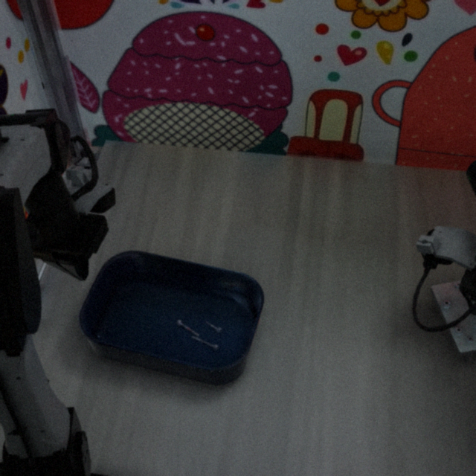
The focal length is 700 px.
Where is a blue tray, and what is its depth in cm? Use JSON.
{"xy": [147, 299], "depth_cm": 106.4}
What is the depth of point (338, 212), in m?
1.17
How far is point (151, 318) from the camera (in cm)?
104.2
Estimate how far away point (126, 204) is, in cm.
119.1
